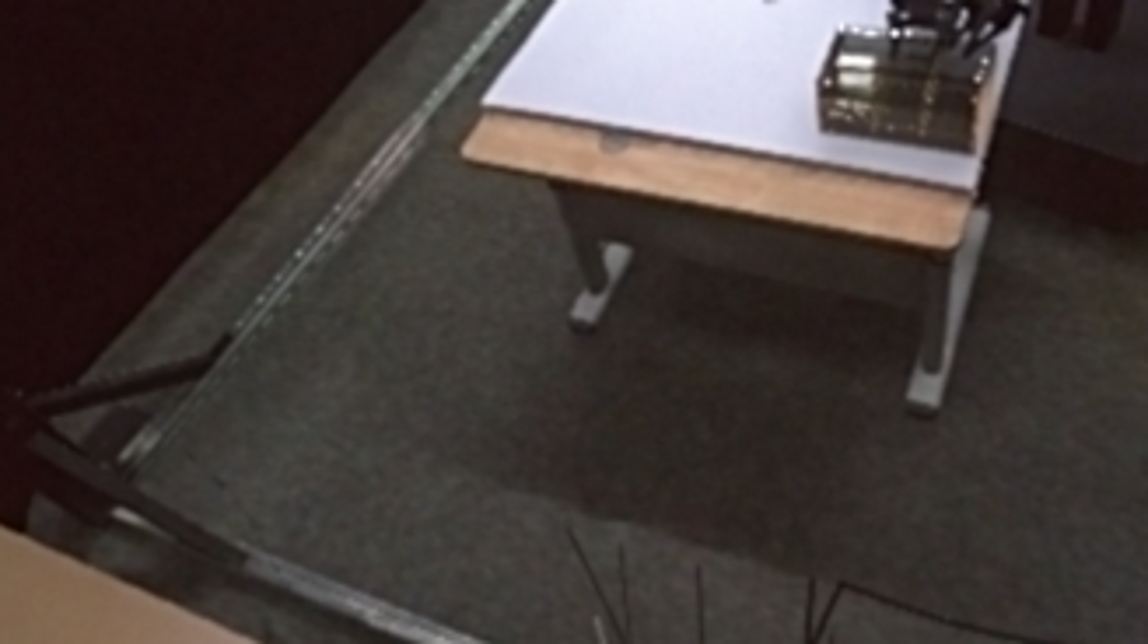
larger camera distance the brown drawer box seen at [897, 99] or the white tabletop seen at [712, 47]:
The white tabletop
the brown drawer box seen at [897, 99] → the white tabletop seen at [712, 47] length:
0.4 m
